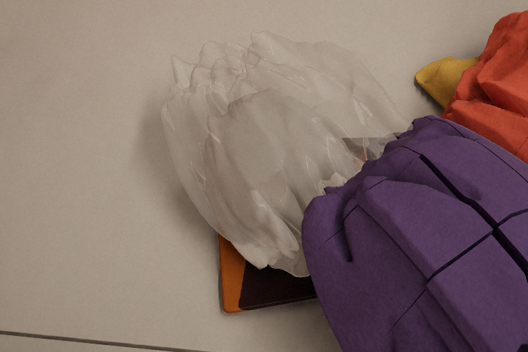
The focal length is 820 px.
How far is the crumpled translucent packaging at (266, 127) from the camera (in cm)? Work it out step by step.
Physical size ~ 12.7 cm
Edge pixels: (203, 217), (327, 42)
Size in pixels = sqrt((327 - 203)**2 + (217 - 42)**2) = 214 px
Depth = focal length * physical size / size in pixels = 820 * 12.7 / 214 = 48.7 cm
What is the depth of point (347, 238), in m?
0.404
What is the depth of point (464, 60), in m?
0.573
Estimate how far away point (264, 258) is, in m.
0.467
